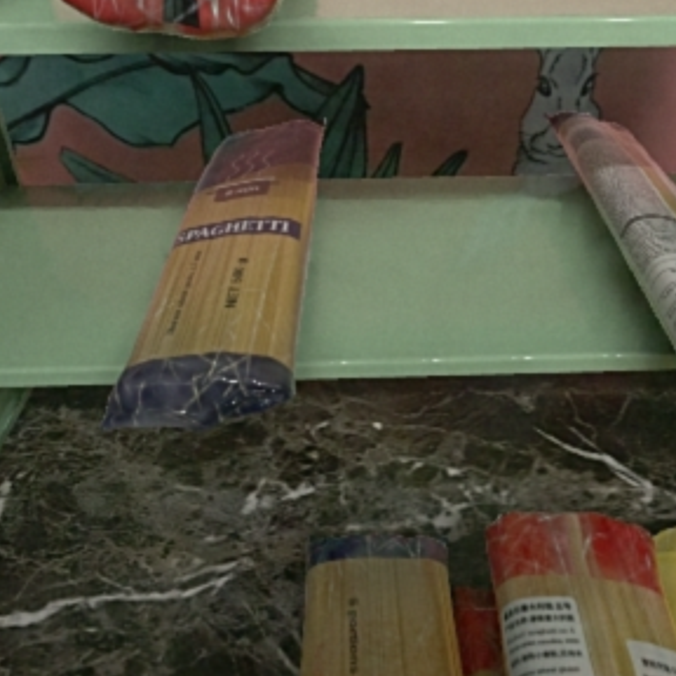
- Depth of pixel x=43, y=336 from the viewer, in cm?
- 32.9 cm
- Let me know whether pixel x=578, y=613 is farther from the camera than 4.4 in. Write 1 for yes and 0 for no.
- 1
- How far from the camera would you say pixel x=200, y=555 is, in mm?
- 379 mm
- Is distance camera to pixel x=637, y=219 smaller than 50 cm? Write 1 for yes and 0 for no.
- 1
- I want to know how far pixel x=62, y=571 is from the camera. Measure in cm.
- 37.5 cm
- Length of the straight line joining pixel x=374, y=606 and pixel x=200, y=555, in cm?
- 10.9 cm
